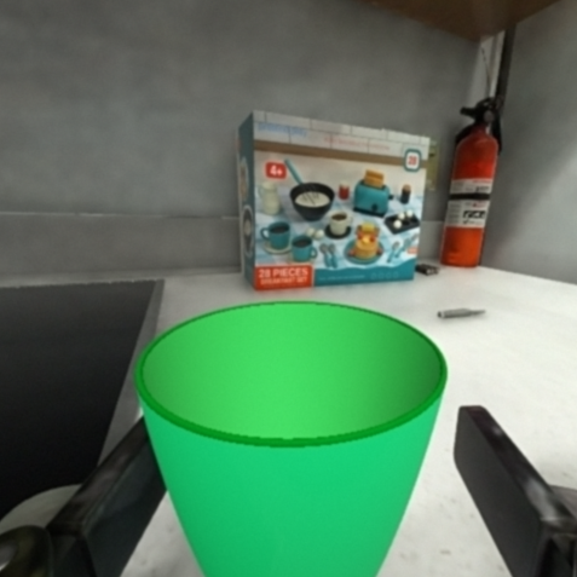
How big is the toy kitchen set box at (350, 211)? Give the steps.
Actual size ≈ 30.3 cm
Endpoints: (238, 198), (420, 219)
Size in pixels = √((420 - 238)² + (219 - 198)²) = 183 px
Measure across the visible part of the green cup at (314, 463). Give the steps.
Actual size ≈ 5.5 cm
Endpoints: (175, 510), (435, 423)
Size in pixels = √((435 - 175)² + (510 - 423)²) = 274 px
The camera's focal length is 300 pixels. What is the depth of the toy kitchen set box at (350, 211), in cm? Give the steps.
Distance from the camera = focal length × actual size / size in pixels = 300 × 30.3 / 183 = 49.7 cm
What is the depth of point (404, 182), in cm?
49.0
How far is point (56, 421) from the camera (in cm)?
15.6
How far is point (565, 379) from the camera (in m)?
0.227
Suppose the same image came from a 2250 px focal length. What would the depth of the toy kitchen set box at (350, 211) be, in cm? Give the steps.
Distance from the camera = focal length × actual size / size in pixels = 2250 × 30.3 / 183 = 372.5 cm
